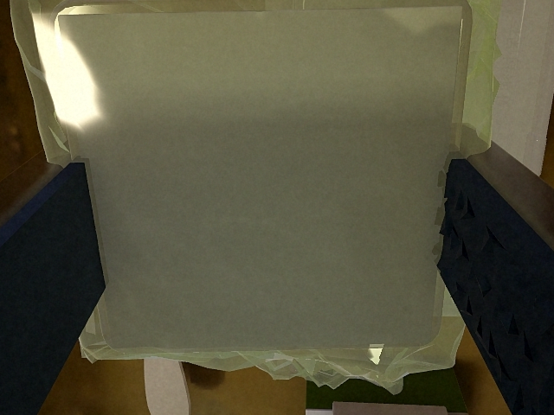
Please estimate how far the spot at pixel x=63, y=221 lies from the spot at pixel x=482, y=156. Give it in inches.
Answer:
Somewhere around 2.2 in.
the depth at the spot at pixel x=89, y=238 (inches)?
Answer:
About 3.1 in from the camera.
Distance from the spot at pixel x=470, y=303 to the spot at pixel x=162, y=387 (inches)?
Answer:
Roughly 5.9 in.
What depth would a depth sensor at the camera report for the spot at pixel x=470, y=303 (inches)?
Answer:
Close to 2.7 in.
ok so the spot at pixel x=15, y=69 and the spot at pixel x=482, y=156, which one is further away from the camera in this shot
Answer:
The spot at pixel x=15, y=69, I'd say.
